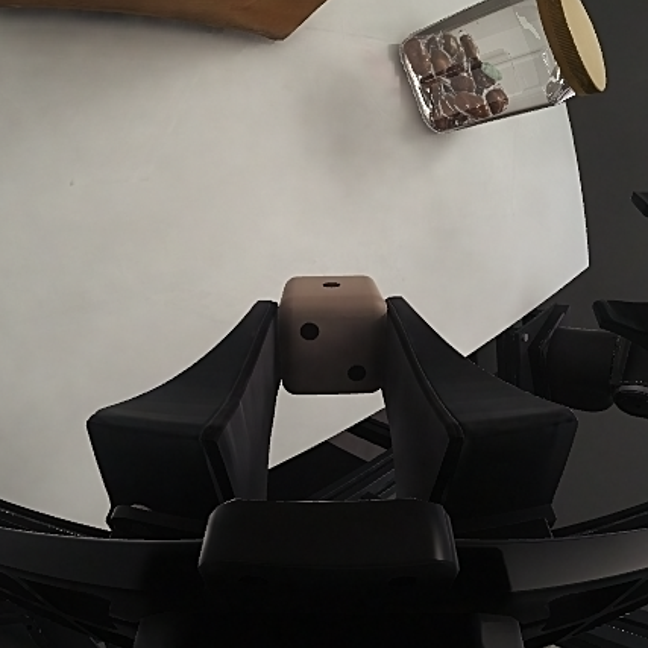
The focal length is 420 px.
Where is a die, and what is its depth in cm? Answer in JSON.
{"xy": [330, 352], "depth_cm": 11.2}
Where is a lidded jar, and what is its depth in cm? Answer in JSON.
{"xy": [463, 61], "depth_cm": 28.8}
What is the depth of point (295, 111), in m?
0.28
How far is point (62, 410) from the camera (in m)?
0.19
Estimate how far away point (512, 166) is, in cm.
44.5
